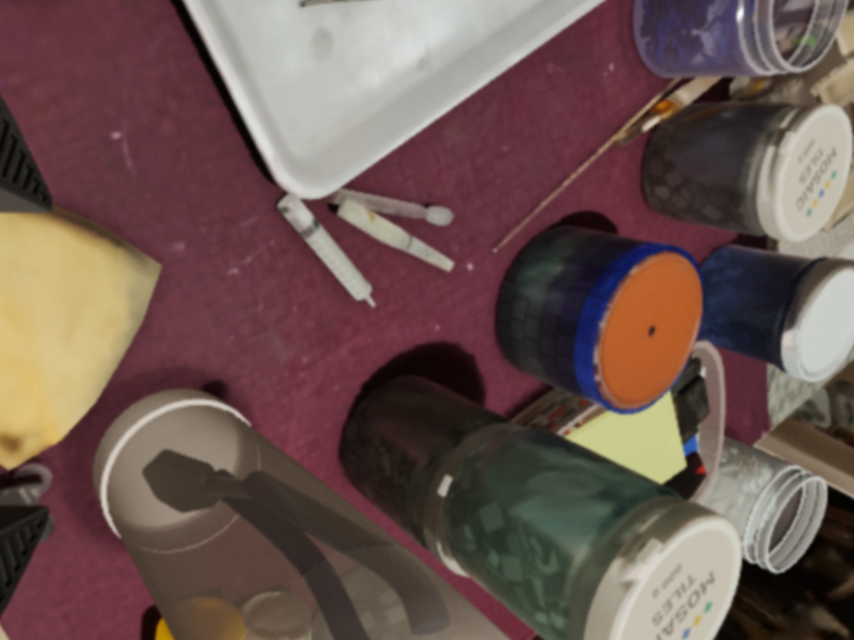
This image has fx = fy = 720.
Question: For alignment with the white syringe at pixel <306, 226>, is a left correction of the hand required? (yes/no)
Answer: No.

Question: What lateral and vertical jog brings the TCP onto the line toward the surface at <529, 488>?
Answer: Right by 7.3 inches, down by 2.7 inches.

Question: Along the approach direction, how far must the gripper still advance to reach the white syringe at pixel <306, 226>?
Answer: 9.3 inches.

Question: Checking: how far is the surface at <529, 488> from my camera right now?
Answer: 14.7 inches.

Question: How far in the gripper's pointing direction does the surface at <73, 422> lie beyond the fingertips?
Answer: 7.6 inches.

